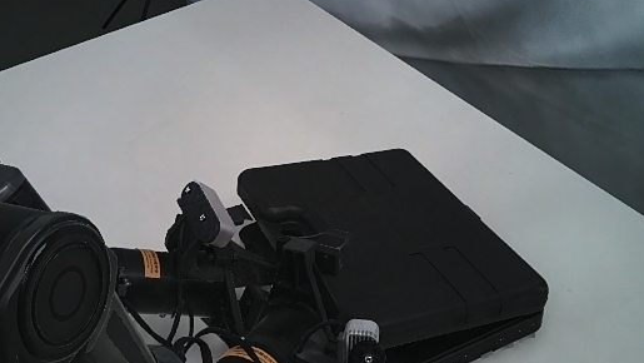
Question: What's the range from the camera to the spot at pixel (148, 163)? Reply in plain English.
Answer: The scene depth at the spot at pixel (148, 163) is 110 cm.

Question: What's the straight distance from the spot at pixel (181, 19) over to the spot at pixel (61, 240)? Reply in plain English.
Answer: Taking depth into account, the spot at pixel (181, 19) and the spot at pixel (61, 240) are 116 cm apart.

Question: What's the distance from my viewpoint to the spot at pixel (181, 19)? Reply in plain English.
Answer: From the lens, the spot at pixel (181, 19) is about 143 cm away.

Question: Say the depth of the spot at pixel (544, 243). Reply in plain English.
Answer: The spot at pixel (544, 243) has a depth from the camera of 90 cm.

